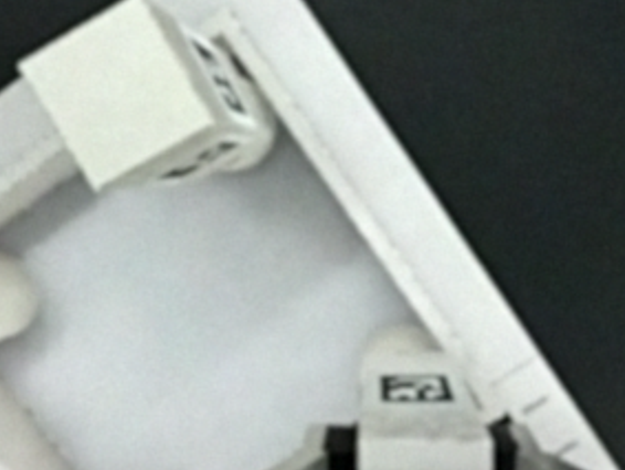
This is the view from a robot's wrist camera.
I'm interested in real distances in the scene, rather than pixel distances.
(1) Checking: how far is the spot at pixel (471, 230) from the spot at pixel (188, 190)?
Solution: 0.108 metres
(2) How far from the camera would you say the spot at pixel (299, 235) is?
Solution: 0.206 metres
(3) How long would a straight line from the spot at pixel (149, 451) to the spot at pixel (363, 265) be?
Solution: 0.114 metres
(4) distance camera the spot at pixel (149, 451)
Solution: 0.225 metres
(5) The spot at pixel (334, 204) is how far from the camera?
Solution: 0.203 metres
